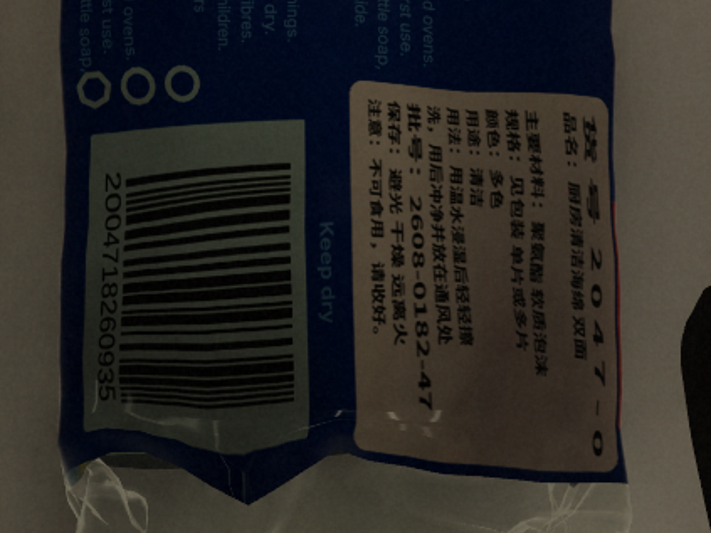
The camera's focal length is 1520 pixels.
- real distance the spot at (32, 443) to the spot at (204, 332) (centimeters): 7.3
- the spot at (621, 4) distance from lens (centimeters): 26.5
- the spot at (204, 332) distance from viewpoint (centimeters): 18.9
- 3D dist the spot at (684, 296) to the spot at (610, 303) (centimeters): 6.7
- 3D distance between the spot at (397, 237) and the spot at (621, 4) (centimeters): 9.4
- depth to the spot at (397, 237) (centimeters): 19.3
